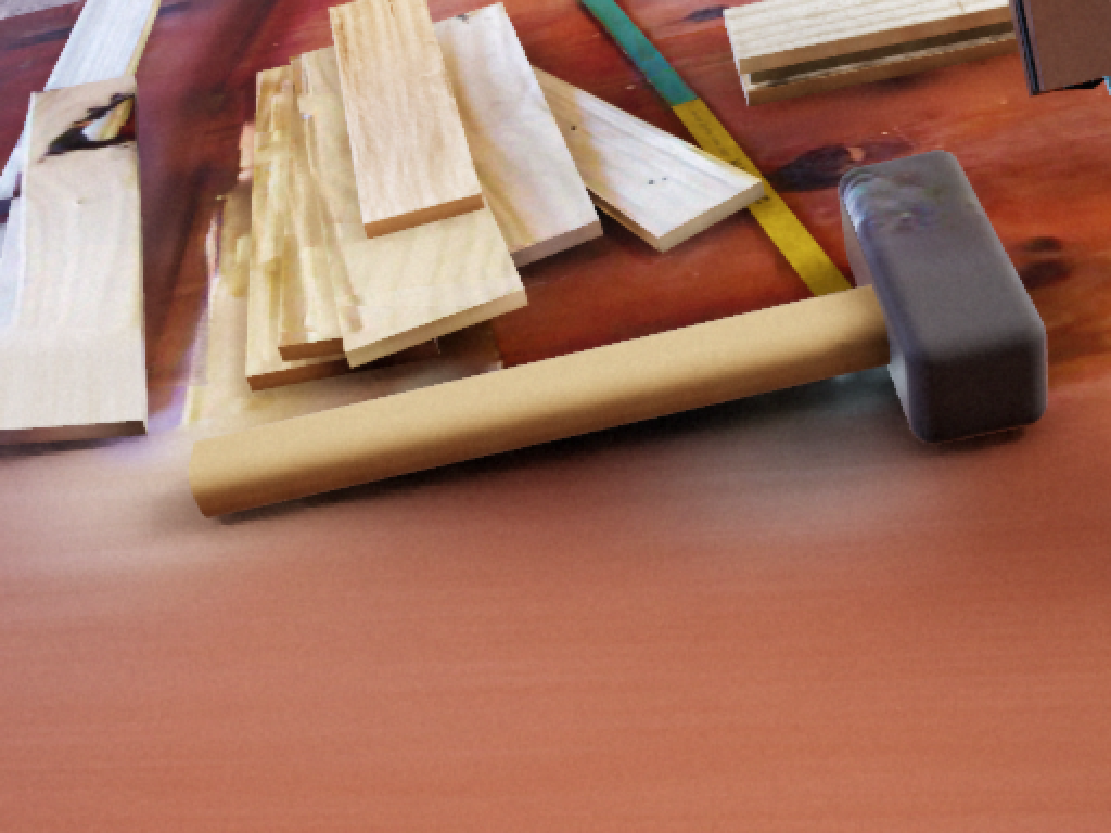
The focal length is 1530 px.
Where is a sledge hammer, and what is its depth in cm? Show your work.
Position in the image: (905, 241)
Edges: (193, 445), (1021, 280)
Apparent size = √((1021 − 193)² + (445 − 280)²) = 844 px
True size ≈ 25.9 cm
Depth = focal length × true size / apparent size = 1530 × 25.9 / 844 = 47.0 cm
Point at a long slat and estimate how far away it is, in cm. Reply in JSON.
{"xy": [862, 72], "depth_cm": 61.7}
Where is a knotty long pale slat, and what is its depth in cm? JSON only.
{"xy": [61, 359], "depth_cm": 56.2}
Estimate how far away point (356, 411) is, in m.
0.483
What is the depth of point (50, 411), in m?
0.538
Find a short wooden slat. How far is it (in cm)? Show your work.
Position in the image: (389, 124)
Edges: (347, 123), (453, 96)
Apparent size = √((453 − 347)² + (123 − 96)²) = 109 px
True size ≈ 4.5 cm
Depth = focal length × true size / apparent size = 1530 × 4.5 / 109 = 63.2 cm
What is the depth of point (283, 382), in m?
0.539
